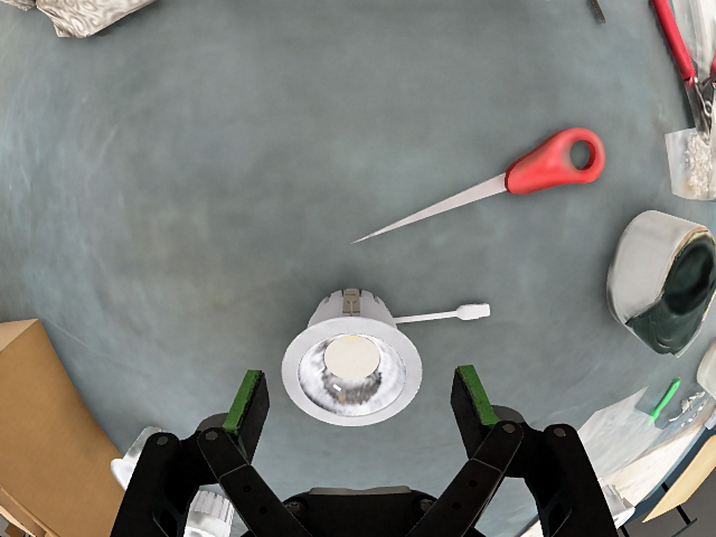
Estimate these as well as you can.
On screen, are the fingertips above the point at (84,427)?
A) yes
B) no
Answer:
A) yes
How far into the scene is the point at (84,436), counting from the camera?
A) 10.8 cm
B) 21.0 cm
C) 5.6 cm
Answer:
B) 21.0 cm
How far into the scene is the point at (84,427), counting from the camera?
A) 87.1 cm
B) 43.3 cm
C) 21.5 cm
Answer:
C) 21.5 cm
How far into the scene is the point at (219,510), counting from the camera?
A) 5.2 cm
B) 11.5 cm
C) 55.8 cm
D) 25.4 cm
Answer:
D) 25.4 cm
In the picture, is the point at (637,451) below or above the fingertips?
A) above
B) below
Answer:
B) below
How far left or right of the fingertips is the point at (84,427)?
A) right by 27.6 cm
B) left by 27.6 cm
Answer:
B) left by 27.6 cm
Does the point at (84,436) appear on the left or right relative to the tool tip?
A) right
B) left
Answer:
B) left
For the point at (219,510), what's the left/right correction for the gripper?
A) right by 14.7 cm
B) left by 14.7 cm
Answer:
B) left by 14.7 cm
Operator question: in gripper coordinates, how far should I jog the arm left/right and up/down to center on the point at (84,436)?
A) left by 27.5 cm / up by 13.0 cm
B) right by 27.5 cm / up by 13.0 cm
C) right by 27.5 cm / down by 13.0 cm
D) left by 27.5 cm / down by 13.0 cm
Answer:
D) left by 27.5 cm / down by 13.0 cm
